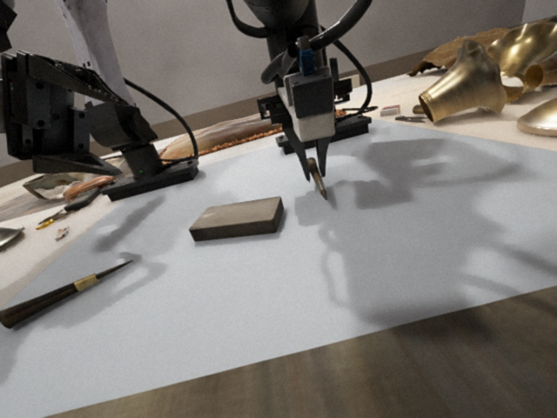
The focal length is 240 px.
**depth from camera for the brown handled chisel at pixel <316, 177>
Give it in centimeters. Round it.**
28

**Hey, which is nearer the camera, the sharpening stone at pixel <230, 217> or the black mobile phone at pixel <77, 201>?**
sharpening stone

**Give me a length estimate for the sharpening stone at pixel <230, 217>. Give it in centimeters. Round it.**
10

